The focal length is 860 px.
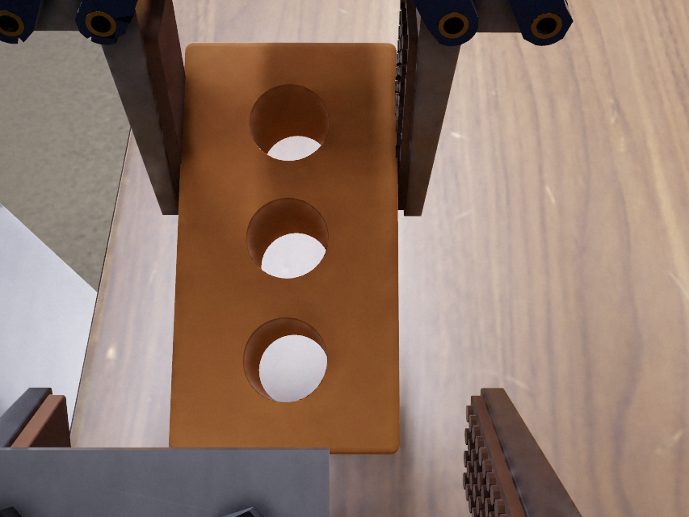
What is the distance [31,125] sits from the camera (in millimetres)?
1505

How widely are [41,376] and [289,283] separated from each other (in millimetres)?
563

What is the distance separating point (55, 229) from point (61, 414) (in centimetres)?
129.4

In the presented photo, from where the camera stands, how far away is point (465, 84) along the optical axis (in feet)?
1.229

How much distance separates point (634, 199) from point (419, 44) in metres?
0.191

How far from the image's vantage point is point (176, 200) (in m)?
0.217

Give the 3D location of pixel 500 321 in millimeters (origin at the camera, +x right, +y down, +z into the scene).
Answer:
(56, 23, 311)

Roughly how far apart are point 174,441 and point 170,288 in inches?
5.08

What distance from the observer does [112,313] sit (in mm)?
312

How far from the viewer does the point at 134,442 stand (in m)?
0.285

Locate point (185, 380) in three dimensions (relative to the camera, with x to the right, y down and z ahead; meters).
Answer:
(-0.037, 0.028, 0.197)

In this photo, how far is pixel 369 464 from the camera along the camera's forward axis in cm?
28.2

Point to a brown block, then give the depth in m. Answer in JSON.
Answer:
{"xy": [357, 308], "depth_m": 0.201}

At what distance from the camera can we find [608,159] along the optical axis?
0.352m

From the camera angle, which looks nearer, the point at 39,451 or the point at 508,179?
the point at 39,451

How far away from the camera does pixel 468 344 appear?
0.306m

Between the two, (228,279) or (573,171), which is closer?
(228,279)

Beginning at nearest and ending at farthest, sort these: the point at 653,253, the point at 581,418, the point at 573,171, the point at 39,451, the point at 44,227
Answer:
the point at 39,451 → the point at 581,418 → the point at 653,253 → the point at 573,171 → the point at 44,227
